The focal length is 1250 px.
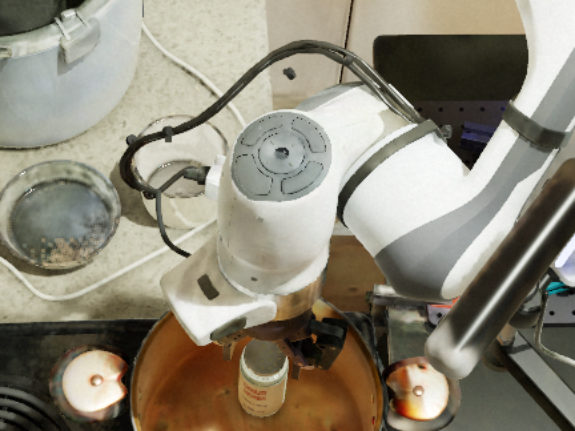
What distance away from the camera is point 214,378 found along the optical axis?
49.06 inches

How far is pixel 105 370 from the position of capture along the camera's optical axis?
108.4 centimetres

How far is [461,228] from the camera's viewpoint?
0.870 m

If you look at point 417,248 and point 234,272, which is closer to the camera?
point 417,248

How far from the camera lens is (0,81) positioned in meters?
1.287

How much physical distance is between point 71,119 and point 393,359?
1.460ft

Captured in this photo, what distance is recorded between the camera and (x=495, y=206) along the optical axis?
0.871m

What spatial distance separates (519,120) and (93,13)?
0.569 meters

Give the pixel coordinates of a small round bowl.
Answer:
(27, 222)

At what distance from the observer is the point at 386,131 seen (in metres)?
0.912

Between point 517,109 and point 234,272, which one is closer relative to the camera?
point 517,109

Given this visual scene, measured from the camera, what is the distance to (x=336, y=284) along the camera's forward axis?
2.392m

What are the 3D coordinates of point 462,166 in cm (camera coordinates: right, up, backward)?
(12.8, 3.5, -91.5)

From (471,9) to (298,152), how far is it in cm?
138.5

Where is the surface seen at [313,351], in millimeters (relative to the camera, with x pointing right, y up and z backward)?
(23, -123, -1118)

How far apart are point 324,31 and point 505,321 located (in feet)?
4.850

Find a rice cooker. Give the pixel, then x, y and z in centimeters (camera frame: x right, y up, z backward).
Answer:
[11, 77], at (-27.8, 13.8, -128.2)

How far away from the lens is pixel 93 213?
1397 millimetres
